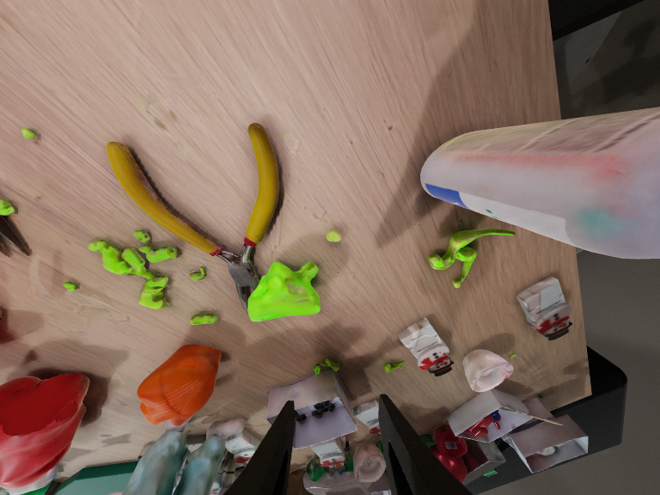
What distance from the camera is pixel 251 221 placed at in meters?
0.110

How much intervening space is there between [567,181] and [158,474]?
0.313 metres

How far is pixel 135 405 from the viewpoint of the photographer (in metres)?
0.189

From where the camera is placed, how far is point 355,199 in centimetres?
12.1

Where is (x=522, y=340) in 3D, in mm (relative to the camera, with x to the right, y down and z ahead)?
(213, 103, 212)

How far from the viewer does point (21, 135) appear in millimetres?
90

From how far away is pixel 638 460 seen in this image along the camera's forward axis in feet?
1.977

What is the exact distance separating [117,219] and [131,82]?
0.072 metres

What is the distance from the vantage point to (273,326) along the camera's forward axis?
0.162m

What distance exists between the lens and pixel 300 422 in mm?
227

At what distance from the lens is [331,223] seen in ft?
0.414

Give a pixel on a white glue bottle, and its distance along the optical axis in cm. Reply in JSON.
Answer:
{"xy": [601, 161], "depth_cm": 4.5}

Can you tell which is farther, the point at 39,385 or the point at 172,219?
the point at 39,385

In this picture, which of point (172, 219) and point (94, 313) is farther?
point (94, 313)

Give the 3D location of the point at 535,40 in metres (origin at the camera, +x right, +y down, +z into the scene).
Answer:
(0.102, -0.103, 0.095)

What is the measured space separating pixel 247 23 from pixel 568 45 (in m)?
0.634

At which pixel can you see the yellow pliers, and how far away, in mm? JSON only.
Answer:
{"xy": [131, 168], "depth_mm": 95}

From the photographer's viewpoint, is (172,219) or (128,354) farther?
(128,354)

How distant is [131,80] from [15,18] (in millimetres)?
38
